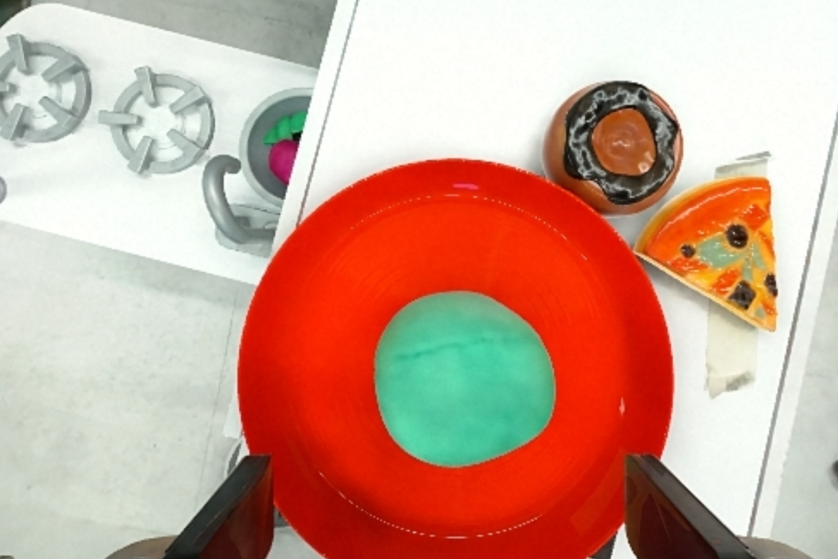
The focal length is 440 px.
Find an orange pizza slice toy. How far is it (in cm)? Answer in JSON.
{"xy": [720, 239], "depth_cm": 19.3}
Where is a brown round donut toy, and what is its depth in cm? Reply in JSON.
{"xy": [628, 133], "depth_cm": 19.0}
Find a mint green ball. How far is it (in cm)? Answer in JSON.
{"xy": [501, 387], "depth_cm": 14.0}
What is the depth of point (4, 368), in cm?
101.0
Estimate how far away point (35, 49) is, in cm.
58.0
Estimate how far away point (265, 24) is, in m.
1.047
